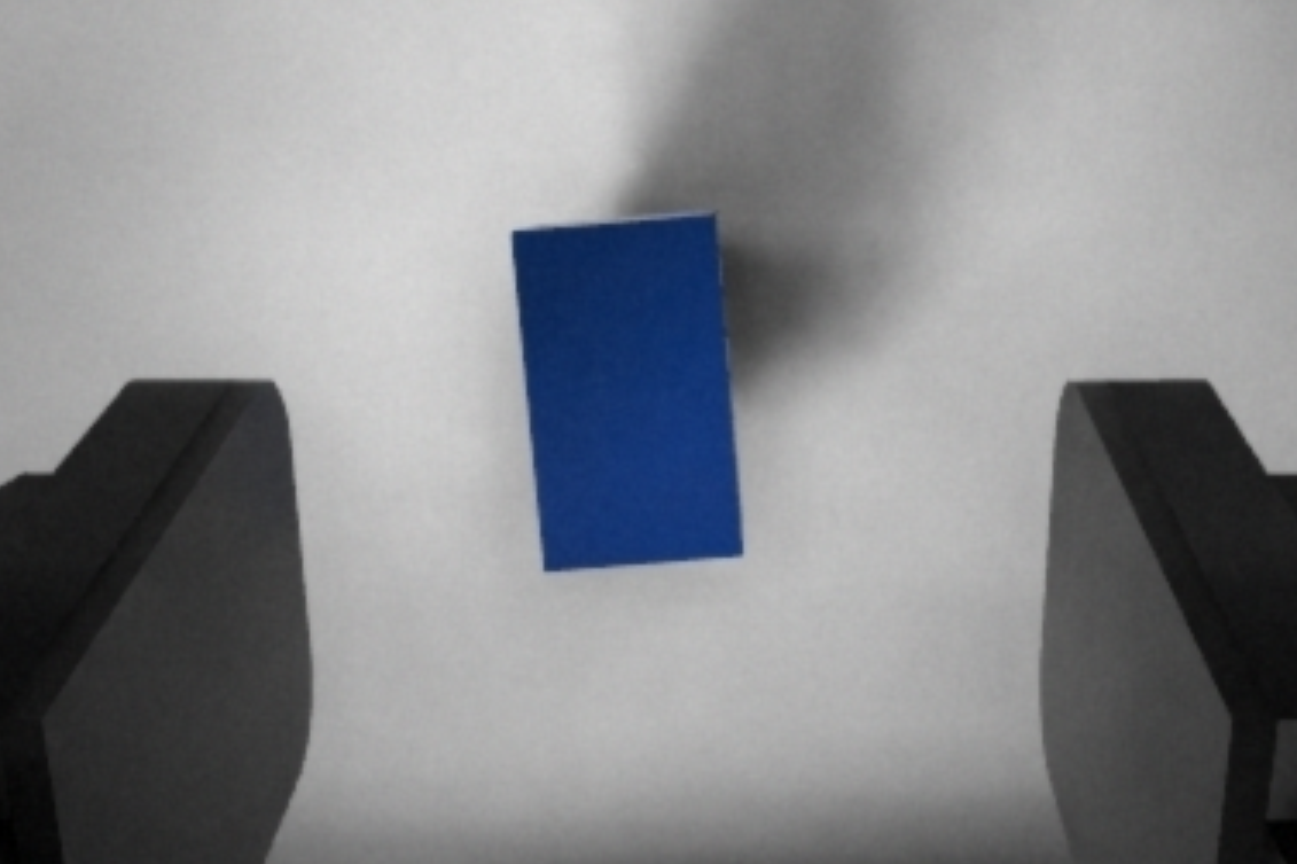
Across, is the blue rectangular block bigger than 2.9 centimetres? No.
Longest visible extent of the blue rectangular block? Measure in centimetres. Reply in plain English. The physical length of the blue rectangular block comes to roughly 2.1 centimetres.
